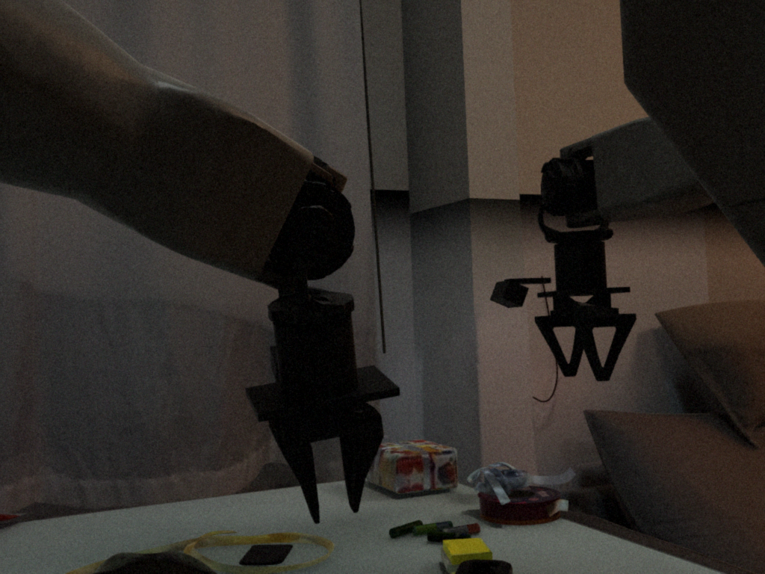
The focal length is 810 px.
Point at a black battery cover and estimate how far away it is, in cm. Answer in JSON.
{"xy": [264, 553], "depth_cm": 79.0}
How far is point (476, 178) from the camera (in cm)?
154.9
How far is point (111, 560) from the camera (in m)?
0.579
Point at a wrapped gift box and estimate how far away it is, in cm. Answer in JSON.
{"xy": [422, 462], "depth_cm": 102.8}
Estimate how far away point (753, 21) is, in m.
0.229
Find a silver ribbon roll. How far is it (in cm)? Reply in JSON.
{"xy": [517, 477], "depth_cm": 88.7}
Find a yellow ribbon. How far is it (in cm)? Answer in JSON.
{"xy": [219, 542], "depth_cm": 83.2}
